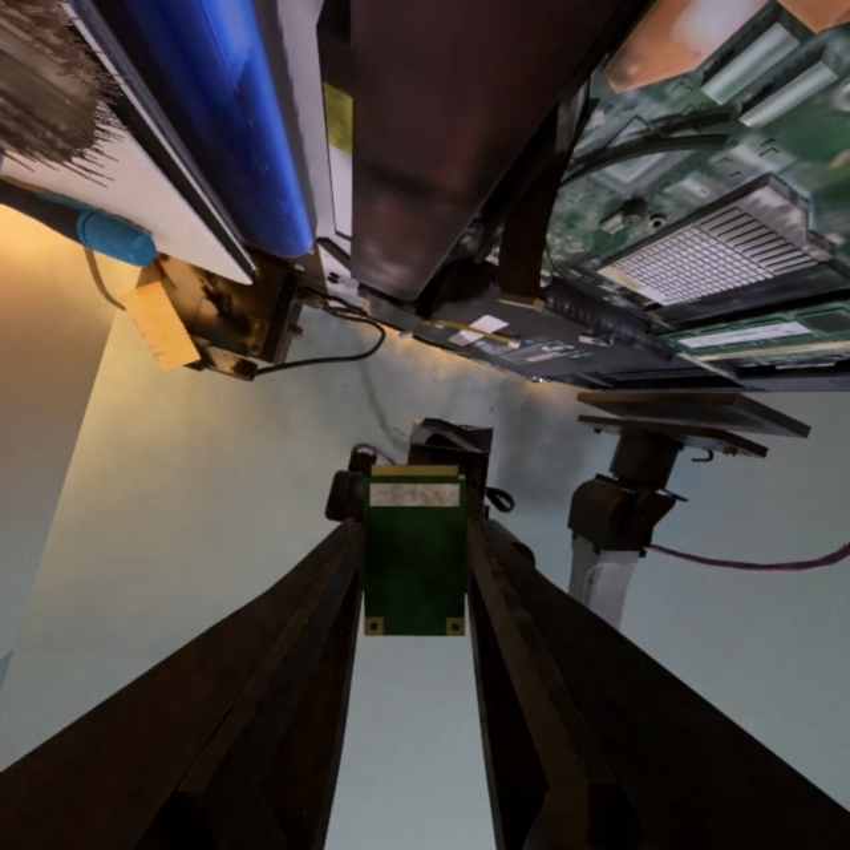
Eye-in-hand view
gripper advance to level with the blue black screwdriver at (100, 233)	10 centimeters
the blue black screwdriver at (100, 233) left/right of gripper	Left
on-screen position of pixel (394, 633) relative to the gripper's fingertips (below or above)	Below
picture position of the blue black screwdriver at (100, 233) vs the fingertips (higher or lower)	Higher
